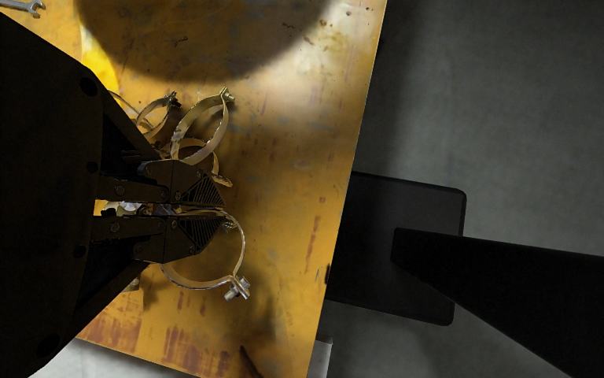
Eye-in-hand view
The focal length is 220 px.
At what distance from the camera does the silver open-end wrench at 19,4 appear, in centimeters? -> 34.1
How much distance separates the camera from pixel 242,63, in centimeters? -> 30.5
farther from camera: the metal pipe clamp at 163,209 or pixel 480,290? -> pixel 480,290
